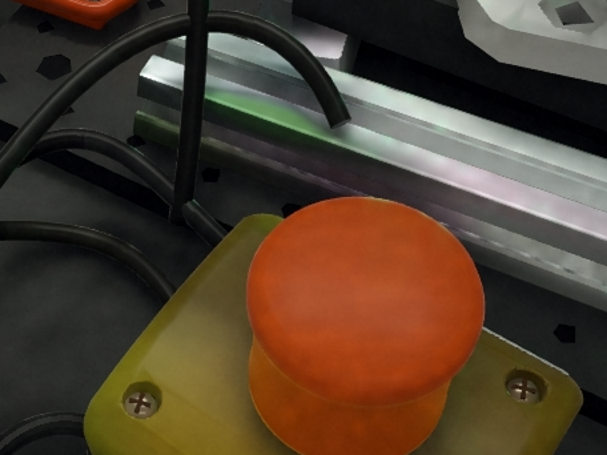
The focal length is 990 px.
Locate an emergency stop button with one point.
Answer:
(349,266)

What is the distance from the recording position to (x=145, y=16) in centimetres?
31.5

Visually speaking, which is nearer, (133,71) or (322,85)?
(322,85)

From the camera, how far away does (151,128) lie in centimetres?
28.0

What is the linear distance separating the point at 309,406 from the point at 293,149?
0.110 metres

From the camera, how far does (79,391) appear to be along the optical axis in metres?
0.253

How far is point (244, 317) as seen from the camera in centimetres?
20.3

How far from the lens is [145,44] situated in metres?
0.250

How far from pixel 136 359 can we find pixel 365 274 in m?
0.061

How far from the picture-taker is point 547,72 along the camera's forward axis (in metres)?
0.260

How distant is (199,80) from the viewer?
255mm

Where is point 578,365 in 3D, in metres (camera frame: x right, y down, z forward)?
(0.066, 0.034, 0.251)

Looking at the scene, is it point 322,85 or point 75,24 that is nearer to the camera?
point 322,85

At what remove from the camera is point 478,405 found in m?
0.194

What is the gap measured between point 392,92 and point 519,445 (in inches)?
4.33

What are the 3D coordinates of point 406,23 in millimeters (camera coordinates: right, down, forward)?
(26, -53, 269)

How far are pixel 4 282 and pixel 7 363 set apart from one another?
0.026m
